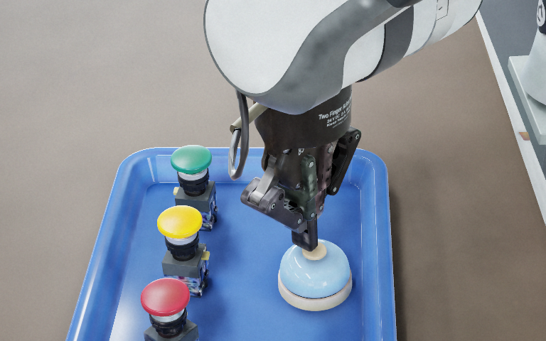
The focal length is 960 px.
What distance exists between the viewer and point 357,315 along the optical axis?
2.647 feet

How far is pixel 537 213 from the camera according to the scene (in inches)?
35.52

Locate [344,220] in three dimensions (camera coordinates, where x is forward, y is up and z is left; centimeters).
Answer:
(90.3, -4.7, -6.7)

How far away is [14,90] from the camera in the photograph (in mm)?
1113

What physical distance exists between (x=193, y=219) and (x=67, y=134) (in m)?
0.301

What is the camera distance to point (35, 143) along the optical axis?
1.029 metres

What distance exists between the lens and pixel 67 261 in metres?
0.880

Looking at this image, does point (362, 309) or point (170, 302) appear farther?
point (362, 309)

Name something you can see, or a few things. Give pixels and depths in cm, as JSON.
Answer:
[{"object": "yellow button", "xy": [190, 271], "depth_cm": 81.1}, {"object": "green button", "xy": [190, 192], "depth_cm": 87.8}, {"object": "red button", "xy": [163, 307], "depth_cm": 71.7}, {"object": "light blue bell", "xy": [311, 291], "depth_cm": 80.1}]

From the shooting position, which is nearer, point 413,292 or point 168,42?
point 413,292

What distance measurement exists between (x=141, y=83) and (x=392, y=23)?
24.68 inches

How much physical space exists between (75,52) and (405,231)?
0.504 metres

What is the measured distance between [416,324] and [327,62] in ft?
1.203

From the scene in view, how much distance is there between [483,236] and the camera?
0.881m

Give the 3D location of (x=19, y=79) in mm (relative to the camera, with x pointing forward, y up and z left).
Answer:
(1132, 108, 300)

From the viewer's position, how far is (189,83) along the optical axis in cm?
111.0

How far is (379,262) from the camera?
32.15 inches
